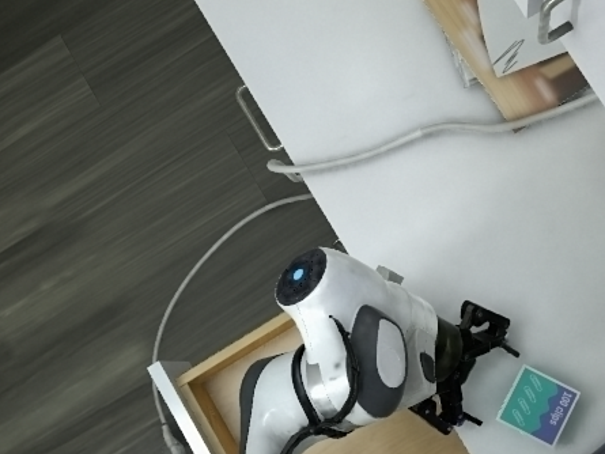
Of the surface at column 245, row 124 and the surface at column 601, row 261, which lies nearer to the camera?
The surface at column 601, row 261.

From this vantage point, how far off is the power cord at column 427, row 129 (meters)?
1.5 m.

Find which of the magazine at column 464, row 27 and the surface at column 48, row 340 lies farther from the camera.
The surface at column 48, row 340.

